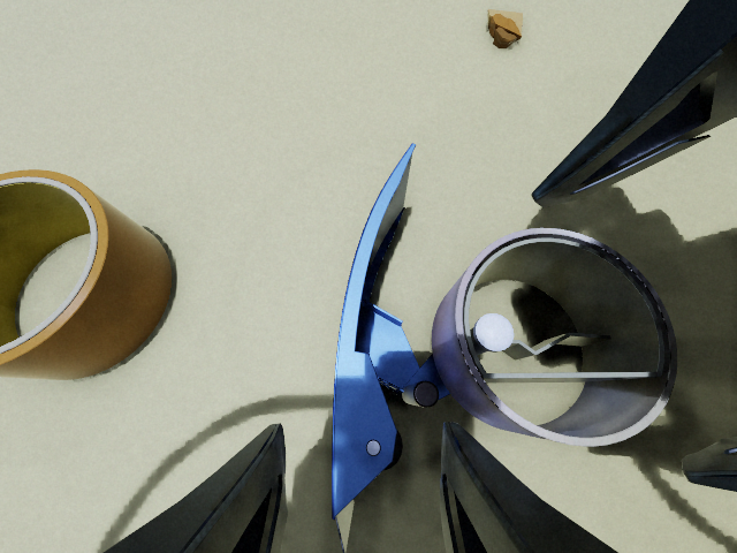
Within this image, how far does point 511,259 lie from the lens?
0.503 feet

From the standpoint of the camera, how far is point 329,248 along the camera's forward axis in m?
0.191

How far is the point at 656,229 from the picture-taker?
0.193 metres

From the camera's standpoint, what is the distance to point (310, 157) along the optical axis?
21.3cm

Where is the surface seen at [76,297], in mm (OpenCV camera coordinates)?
(-116, 8, 133)

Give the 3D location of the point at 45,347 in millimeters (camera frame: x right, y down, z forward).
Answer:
(-125, 27, 130)

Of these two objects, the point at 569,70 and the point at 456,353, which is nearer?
the point at 456,353

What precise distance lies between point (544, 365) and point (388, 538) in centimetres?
10.8

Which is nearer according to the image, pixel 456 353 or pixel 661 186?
pixel 456 353

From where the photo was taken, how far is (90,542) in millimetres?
146

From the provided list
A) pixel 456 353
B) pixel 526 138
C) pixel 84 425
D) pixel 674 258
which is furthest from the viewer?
pixel 526 138

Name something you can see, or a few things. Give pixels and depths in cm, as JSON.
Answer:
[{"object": "blue curved panel", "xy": [375, 445], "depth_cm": 10.7}, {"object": "brown tape roll", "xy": [129, 293], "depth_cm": 15.3}, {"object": "brown angular chunks", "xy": [513, 22], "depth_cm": 24.0}, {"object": "pale hollow cylinder", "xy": [633, 400], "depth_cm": 12.7}]

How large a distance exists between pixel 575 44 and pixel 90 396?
14.82 inches

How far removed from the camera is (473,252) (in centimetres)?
18.9

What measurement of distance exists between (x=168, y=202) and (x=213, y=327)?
0.086m

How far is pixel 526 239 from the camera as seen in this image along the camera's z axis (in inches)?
5.60

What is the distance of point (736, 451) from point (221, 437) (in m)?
0.190

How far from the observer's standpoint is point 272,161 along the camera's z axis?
212 mm
